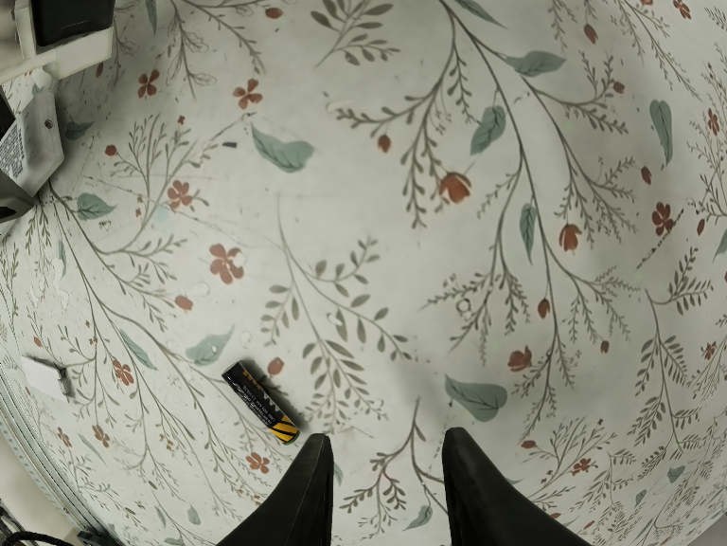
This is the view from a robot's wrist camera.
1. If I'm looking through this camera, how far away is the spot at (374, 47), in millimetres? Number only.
107
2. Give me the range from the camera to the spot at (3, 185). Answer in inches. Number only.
3.1
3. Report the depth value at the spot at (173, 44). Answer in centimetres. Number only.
10.7
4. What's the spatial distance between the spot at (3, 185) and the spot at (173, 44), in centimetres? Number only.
10.1
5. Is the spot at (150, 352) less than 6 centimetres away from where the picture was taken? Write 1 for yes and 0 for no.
0
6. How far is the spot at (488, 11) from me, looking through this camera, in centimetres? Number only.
10.0
